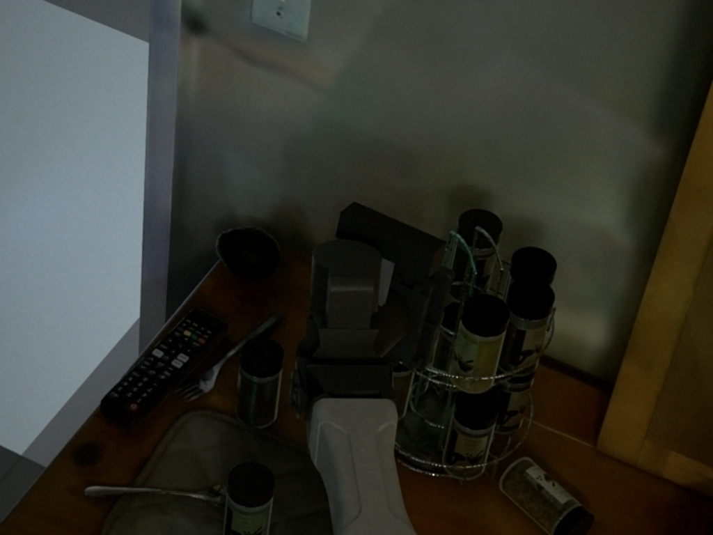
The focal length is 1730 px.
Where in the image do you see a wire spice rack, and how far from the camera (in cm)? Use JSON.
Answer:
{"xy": [429, 441], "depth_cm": 176.1}

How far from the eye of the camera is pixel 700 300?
1.623 m

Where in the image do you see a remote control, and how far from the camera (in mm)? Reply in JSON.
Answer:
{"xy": [127, 409], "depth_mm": 1725}

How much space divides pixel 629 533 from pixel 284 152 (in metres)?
0.546

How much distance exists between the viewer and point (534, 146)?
1.714m

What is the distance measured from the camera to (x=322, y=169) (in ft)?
6.119

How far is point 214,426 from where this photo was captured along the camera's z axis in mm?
1738

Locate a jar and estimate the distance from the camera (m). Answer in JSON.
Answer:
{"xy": [469, 359], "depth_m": 1.595}

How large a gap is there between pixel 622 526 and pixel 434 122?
446mm

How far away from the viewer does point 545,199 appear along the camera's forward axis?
1.749 m

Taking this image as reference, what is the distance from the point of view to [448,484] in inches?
68.27

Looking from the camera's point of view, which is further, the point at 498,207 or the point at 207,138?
the point at 207,138

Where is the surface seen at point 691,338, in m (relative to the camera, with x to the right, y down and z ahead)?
(0.320, 0.067, 1.652)

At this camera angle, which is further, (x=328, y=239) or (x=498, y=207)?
(x=328, y=239)

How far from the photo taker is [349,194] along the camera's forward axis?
1.870 m

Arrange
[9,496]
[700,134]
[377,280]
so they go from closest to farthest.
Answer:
[377,280], [700,134], [9,496]

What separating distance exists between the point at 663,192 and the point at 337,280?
0.437 meters

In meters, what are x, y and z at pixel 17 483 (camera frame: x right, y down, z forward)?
(-0.543, 0.346, 2.771)

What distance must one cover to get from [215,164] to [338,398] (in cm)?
63.0

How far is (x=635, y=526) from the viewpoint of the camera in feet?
5.648
